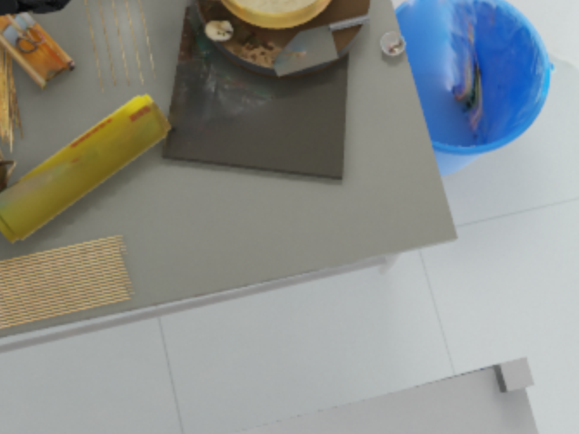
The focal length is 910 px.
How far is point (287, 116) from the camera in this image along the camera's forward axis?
2042mm

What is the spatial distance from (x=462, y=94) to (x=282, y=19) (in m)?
1.062

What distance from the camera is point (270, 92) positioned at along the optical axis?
2054 millimetres

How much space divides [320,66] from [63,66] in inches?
22.61

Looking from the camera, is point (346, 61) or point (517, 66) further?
point (517, 66)

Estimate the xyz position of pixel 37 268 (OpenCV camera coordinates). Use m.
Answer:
(-0.535, 0.109, 1.976)

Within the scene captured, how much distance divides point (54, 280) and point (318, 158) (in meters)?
0.624

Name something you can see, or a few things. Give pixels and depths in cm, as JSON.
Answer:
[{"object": "yellow cling film roll", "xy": [19, 222], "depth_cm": 190.6}, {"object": "dark cutting board", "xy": [246, 102], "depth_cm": 204.7}, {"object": "long wooden tray", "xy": [54, 61], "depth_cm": 205.3}, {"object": "round brown stand", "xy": [254, 40], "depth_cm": 201.5}]

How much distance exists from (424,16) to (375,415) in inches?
68.68

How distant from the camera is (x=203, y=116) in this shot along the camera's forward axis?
2038 millimetres

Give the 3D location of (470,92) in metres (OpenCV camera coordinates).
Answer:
(0.575, -0.394, 2.852)

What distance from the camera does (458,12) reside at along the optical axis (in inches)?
99.16

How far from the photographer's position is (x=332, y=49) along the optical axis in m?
2.011

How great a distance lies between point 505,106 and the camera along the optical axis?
8.701 ft

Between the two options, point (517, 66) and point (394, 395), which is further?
point (517, 66)

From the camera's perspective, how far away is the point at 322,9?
6.613ft

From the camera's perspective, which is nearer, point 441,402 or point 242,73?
point 441,402

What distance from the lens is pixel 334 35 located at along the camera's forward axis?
202.1cm
